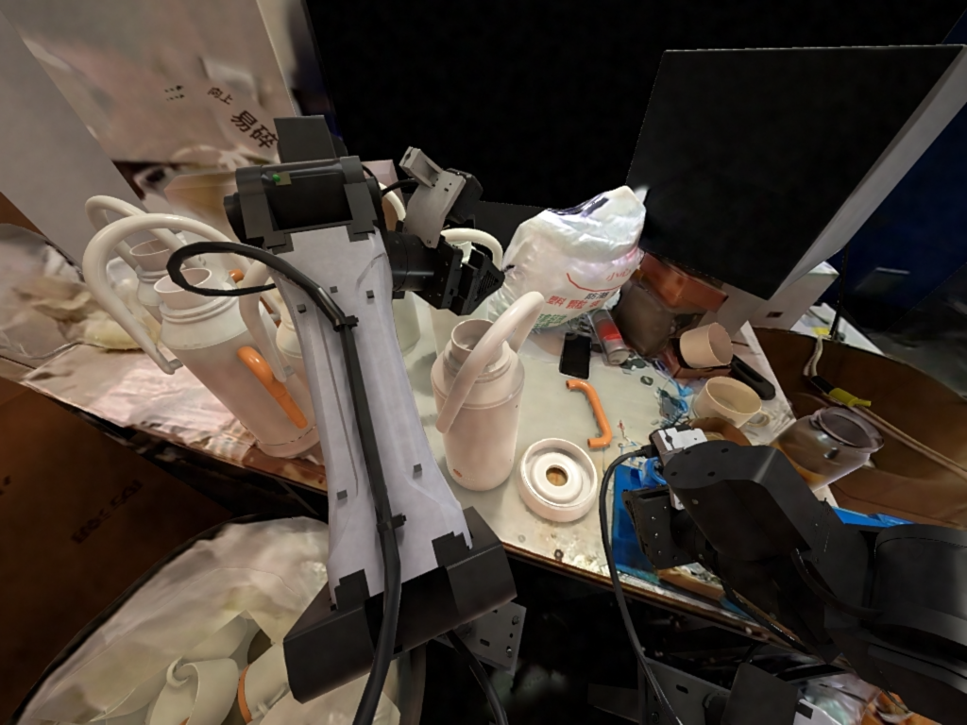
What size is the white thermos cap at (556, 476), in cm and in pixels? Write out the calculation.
True size ≈ 15.9 cm
Endpoints: (556, 438), (556, 520)
Size in the image = 520 − 438 = 82 px
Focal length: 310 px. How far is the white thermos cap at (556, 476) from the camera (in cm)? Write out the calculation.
Distance = focal length × true size ÷ size in the image = 310 × 15.9 ÷ 82 = 60.1 cm
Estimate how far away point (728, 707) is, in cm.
33.7
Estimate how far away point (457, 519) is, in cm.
14.1
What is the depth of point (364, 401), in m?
0.141
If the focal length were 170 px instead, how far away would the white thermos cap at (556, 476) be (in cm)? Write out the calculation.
Distance = focal length × true size ÷ size in the image = 170 × 15.9 ÷ 82 = 33.0 cm
